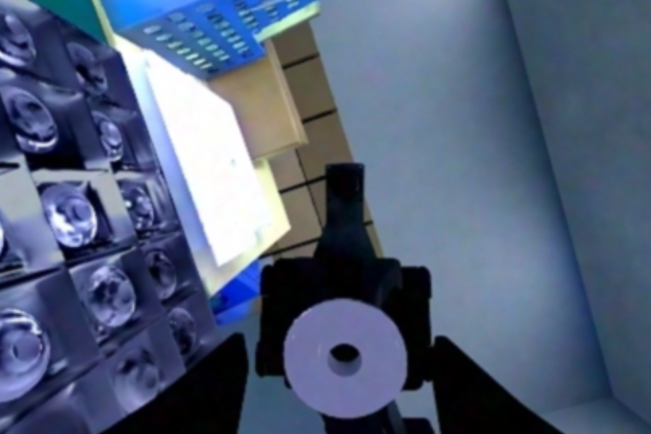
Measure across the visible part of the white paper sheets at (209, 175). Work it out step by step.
Physical size ≈ 23.3 cm
Edges: (169, 66), (238, 254)
Size in pixels = √((238 − 169)² + (254 − 66)²) = 200 px
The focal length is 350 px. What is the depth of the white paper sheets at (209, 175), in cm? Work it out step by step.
Distance = focal length × physical size / size in pixels = 350 × 23.3 / 200 = 40.8 cm
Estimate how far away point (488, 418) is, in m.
0.064
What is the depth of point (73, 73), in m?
0.240
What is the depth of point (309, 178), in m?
1.766
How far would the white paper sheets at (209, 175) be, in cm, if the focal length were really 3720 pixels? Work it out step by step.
Distance = focal length × physical size / size in pixels = 3720 × 23.3 / 200 = 433.4 cm
